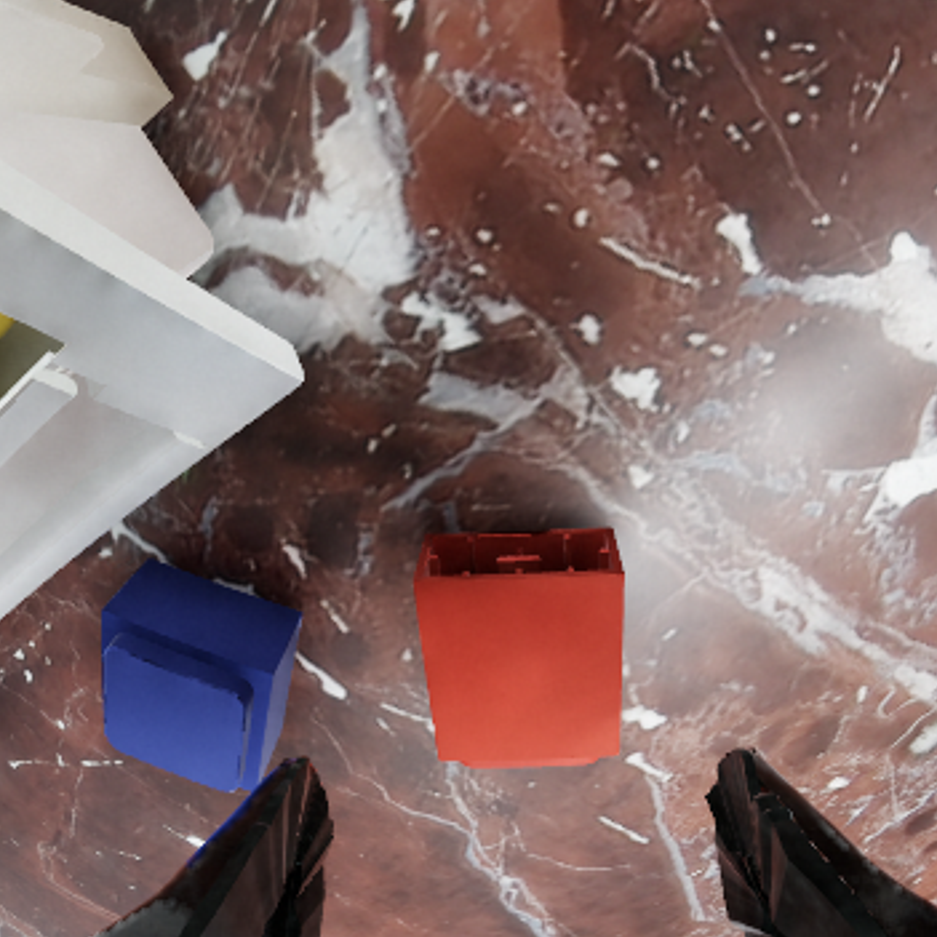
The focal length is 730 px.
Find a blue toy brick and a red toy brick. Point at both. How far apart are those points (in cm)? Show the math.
Blue toy brick: pixel (169, 642), depth: about 10.5 cm
Red toy brick: pixel (516, 698), depth: about 11.2 cm
Gap in the image plane: about 5.8 cm
Depth gap = 11.2 - 10.5 = 0.7 cm
Distance = sqrt(gap in the image plane^2 + depth gap^2) = sqrt(5.8^2 + 0.7^2) = 5.8 cm
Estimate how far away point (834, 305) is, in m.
0.112
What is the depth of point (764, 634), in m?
0.128
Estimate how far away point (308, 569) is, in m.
0.123
